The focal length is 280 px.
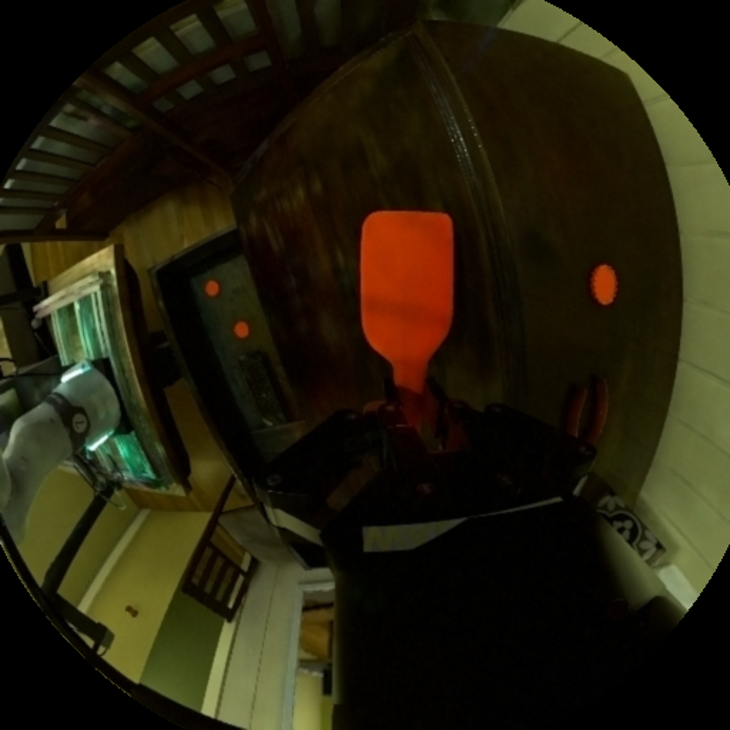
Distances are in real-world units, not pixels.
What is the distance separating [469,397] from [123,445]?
27.97 inches

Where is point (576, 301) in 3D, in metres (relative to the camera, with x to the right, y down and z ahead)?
(0.160, -0.048, 0.166)

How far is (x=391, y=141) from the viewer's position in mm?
159

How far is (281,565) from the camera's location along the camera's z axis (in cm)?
115.4

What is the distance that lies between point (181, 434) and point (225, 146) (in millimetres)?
1514

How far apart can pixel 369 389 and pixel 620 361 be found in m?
0.263

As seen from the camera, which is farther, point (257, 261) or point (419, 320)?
point (257, 261)

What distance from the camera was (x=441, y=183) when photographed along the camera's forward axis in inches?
6.07

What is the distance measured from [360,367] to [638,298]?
0.969 ft

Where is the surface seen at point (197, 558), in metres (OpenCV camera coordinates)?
(-0.707, 0.815, 0.834)

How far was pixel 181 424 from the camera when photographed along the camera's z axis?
135.3 centimetres

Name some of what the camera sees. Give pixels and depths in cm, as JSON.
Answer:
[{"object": "side cutters", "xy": [599, 421], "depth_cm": 19.4}, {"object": "chair", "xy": [254, 532], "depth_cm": 102.4}, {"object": "black remote control", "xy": [273, 405], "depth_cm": 55.4}, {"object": "orange spatula", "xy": [415, 251], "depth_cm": 14.3}]

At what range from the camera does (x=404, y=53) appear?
0.358 ft

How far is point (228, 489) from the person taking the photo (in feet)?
4.141

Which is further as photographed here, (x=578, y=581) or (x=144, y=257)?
(x=144, y=257)

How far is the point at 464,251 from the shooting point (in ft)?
0.552

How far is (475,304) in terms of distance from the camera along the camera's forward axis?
0.590ft

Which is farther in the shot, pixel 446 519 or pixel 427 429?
pixel 427 429
